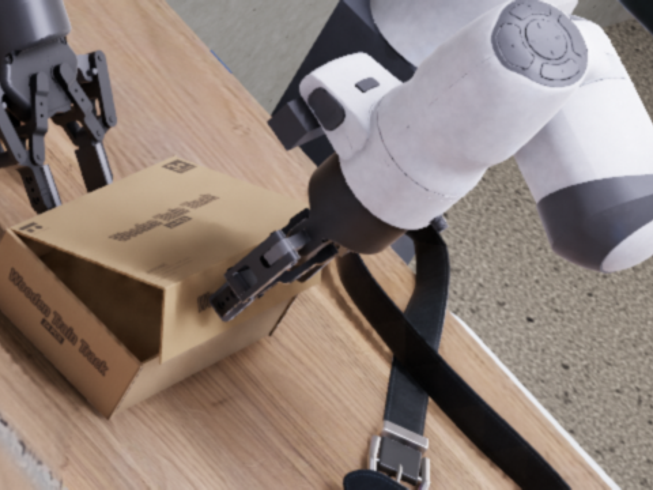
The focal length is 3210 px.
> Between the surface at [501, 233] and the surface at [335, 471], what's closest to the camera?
The surface at [335, 471]
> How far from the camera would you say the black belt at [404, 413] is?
2.47m
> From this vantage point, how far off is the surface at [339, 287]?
2.55m
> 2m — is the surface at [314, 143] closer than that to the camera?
No
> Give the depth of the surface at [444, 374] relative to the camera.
2.48m
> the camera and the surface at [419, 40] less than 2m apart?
No
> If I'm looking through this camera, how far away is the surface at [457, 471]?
2.45m
